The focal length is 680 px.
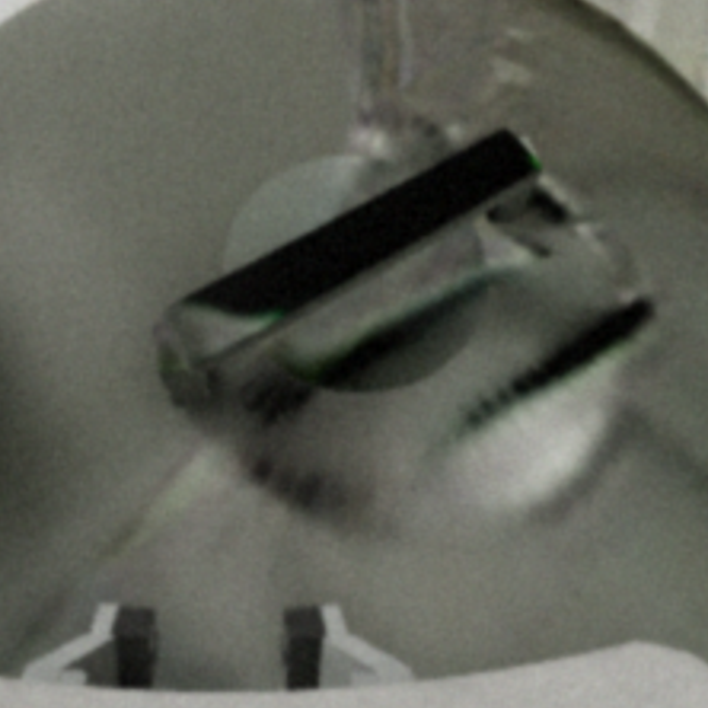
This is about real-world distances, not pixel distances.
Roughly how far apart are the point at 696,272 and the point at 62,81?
0.277 m

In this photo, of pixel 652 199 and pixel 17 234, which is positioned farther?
pixel 652 199

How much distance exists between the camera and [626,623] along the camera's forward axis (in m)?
0.206

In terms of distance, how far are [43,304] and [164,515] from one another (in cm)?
8.4

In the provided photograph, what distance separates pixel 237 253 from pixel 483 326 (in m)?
0.087

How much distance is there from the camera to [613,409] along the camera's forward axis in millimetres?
226

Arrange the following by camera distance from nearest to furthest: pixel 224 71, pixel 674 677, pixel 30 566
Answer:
pixel 674 677 → pixel 30 566 → pixel 224 71

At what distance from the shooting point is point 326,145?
0.248m

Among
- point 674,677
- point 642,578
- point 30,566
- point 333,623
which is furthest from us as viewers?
point 642,578

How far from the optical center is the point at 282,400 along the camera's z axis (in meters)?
0.212

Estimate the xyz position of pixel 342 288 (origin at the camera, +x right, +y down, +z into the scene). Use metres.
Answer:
(-0.003, -0.018, 0.190)

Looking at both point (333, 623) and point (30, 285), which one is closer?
point (333, 623)

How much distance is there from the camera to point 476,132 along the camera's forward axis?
26.0 cm

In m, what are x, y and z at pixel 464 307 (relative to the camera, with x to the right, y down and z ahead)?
(0.037, -0.015, 0.230)

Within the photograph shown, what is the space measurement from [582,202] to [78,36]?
234mm

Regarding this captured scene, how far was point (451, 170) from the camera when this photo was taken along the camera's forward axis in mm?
206

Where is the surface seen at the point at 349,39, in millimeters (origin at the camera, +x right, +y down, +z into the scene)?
(1, -135, 274)

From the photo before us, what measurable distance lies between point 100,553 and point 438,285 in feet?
0.458

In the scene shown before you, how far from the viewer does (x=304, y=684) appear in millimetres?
160

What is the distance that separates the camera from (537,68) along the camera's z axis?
0.923 feet

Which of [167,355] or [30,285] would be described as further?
[30,285]

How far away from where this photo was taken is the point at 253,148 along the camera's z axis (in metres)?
0.245

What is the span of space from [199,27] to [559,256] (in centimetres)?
18.2
